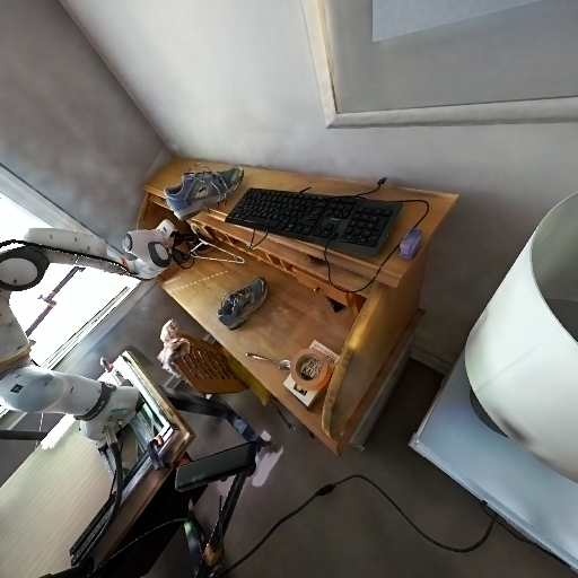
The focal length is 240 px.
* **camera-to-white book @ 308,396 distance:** 708 mm
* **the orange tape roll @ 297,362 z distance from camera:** 731 mm
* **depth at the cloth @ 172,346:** 947 mm
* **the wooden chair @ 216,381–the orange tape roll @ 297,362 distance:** 467 mm
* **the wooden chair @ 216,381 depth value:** 1008 mm
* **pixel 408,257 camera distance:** 416 mm
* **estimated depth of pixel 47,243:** 658 mm
